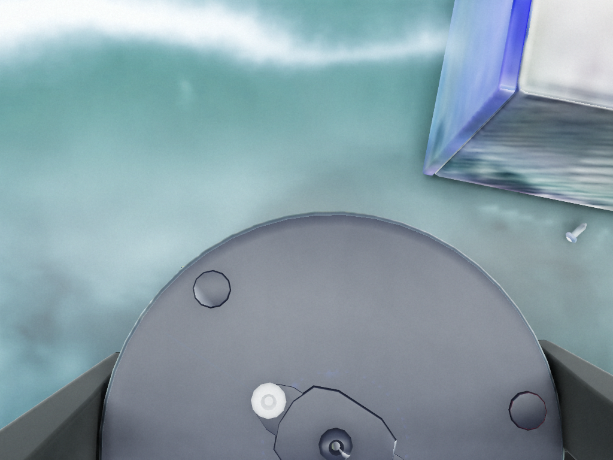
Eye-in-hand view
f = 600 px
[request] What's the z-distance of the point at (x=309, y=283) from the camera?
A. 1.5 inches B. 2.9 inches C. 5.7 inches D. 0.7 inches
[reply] B. 2.9 inches
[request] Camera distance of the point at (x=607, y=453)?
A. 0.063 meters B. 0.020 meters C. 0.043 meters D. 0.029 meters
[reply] A. 0.063 meters
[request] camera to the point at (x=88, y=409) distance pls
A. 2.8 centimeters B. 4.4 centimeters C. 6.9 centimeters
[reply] C. 6.9 centimeters
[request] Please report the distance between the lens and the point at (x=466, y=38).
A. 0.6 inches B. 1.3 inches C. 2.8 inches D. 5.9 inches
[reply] D. 5.9 inches
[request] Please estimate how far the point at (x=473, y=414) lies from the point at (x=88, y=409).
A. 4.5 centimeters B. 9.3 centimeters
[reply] A. 4.5 centimeters
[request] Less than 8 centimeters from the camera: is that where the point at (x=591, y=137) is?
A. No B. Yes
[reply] A. No
